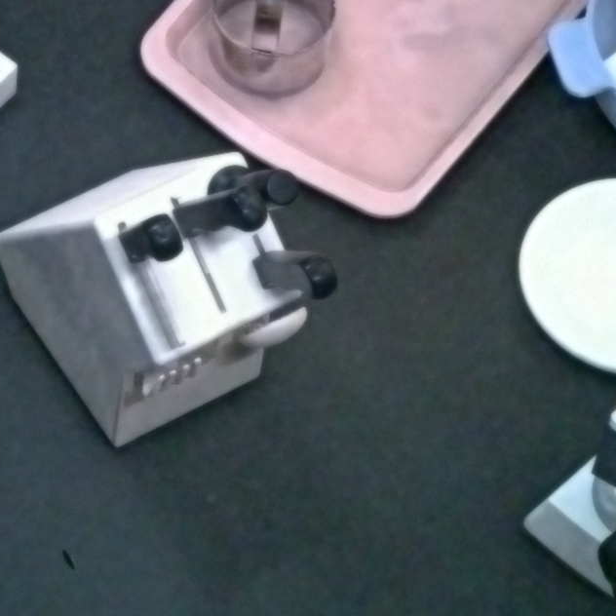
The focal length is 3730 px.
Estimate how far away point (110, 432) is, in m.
1.569
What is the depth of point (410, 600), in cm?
154.9
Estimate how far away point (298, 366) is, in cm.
160.8
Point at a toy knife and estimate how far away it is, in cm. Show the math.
Location: (295, 266)
Edges: (294, 291), (296, 251)
Size in pixels = √((296 − 294)² + (291 − 251)²) = 40 px
True size ≈ 1.6 cm
Depth = focal length × true size / size in pixels = 3730 × 1.6 / 40 = 149.2 cm
